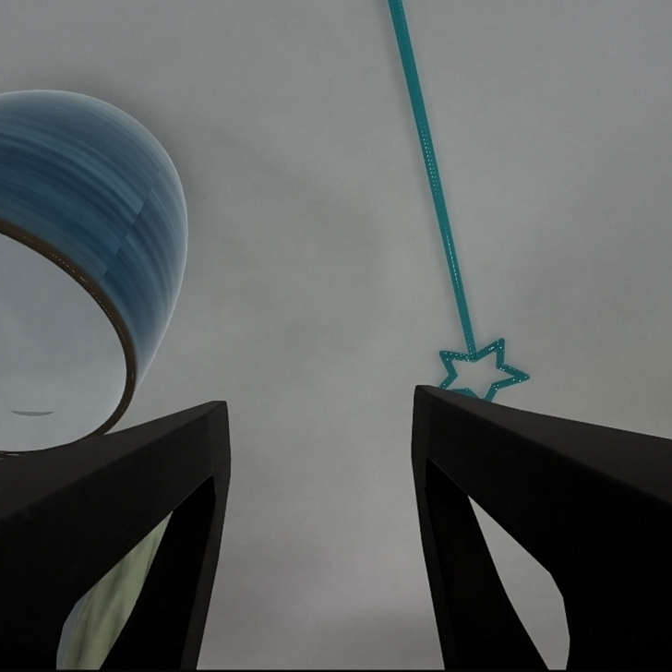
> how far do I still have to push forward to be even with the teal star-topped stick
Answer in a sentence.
The forward offset of the teal star-topped stick from the gripper's fingertips along the approach axis is 11.0 cm.
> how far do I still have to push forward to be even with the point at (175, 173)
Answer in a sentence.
The forward offset of the point at (175, 173) from the gripper's fingertips along the approach axis is 10.1 cm.
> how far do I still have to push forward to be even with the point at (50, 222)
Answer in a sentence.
The forward offset of the point at (50, 222) from the gripper's fingertips along the approach axis is 2.9 cm.
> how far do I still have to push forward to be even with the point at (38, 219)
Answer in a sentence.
The forward offset of the point at (38, 219) from the gripper's fingertips along the approach axis is 2.8 cm.
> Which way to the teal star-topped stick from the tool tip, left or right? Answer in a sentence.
With respect to the fingers, the teal star-topped stick is located on the right.
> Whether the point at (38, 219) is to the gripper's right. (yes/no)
No
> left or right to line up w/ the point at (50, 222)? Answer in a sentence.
The side of the gripper that the point at (50, 222) is on is the left.
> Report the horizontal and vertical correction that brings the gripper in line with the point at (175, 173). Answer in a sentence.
To face the point at (175, 173) head-on, the hand should translate 4.7 cm left and 3.3 cm up.
